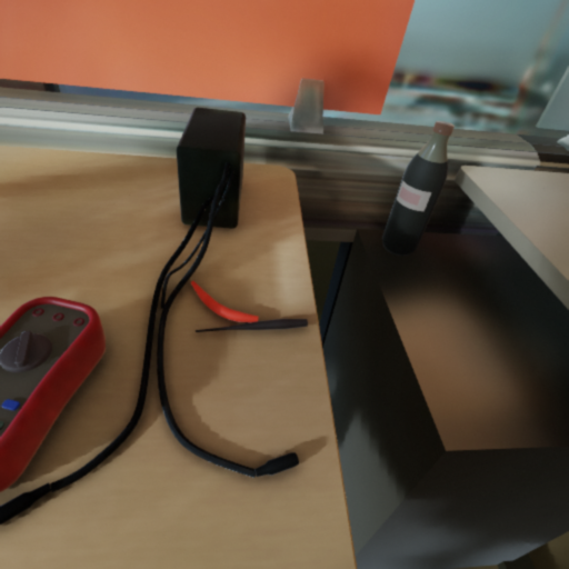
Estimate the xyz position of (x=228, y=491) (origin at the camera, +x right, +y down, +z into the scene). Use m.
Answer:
(-0.039, 0.143, 0.268)

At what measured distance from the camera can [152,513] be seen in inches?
9.93

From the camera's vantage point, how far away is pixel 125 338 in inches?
13.94

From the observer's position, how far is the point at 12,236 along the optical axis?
0.442m

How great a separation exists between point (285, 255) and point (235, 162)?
0.401ft

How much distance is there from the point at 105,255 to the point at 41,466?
23.5 cm

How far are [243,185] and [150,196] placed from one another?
0.457 ft

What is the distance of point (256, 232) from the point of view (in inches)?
19.83

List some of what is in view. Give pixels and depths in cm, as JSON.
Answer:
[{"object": "red curved rod", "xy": [218, 308], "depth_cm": 38.2}, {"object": "black tapered rod", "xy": [297, 323], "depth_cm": 38.0}]

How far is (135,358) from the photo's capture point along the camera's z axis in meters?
0.339

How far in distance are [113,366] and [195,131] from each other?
29.0cm

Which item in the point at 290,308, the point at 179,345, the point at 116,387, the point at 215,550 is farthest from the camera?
the point at 290,308

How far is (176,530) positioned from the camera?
0.247m

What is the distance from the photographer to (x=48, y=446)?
27.6cm

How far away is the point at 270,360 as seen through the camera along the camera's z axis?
35.4 cm

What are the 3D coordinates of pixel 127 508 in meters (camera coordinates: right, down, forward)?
(-0.103, 0.146, 0.253)

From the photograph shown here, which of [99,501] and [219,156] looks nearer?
[99,501]

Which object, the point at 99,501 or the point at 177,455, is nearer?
the point at 99,501
